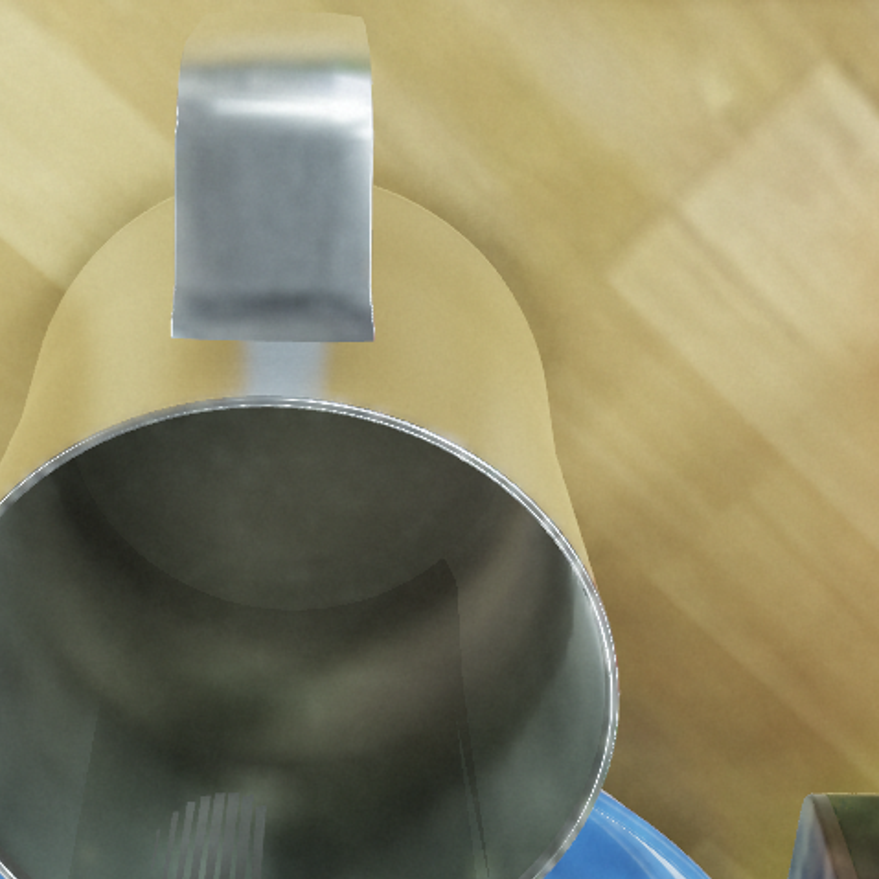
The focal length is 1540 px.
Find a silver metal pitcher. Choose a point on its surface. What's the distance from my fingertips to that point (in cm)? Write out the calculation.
Where the fingertips would meet: at (278, 788), depth ≈ 14.0 cm
Silver metal pitcher: at (262, 519), depth ≈ 23.1 cm
Forward = object depth − fingertip depth = 23.1 − 14.0 = 9.1 cm
Right of the fingertips ≈ -0.7 cm
Down from the fingertips ≈ -2.5 cm
Straight-line distance = √(forward² + right² + down²) = √(9.1² + (-0.7)² + (-2.5)²) = 9.5 cm
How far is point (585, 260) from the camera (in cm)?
21.5
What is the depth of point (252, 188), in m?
0.131
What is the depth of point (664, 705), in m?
0.248
